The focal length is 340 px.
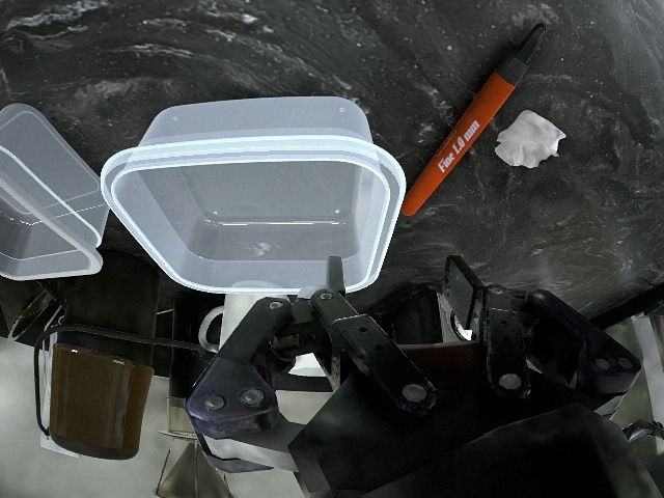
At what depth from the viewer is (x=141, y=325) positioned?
291 millimetres

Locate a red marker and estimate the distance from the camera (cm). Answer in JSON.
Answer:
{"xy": [470, 128], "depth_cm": 16.5}

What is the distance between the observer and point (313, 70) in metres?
0.149

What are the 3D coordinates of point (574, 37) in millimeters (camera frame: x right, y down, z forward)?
(124, -108, 117)

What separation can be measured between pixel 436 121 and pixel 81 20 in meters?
0.200

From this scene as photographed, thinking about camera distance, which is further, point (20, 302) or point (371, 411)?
point (20, 302)

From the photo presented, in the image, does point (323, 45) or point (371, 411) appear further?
point (323, 45)

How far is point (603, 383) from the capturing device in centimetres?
7.3

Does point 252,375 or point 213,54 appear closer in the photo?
point 252,375

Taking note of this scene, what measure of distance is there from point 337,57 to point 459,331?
1.013ft

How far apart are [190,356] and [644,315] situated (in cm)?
84.0

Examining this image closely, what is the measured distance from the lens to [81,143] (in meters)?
0.176

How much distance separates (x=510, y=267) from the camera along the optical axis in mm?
350

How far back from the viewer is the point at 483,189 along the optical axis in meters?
0.231

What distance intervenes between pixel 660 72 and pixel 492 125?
12.9 cm

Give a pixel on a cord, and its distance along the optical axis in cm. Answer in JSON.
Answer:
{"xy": [92, 330], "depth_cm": 24.1}

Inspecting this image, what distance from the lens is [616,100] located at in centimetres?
14.4

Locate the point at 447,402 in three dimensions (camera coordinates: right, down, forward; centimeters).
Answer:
(2.9, 3.9, 7.6)

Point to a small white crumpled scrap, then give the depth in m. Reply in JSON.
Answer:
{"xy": [535, 144], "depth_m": 0.175}

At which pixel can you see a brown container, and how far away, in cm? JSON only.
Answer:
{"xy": [88, 390], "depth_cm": 22.3}

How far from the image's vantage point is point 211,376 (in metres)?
0.082
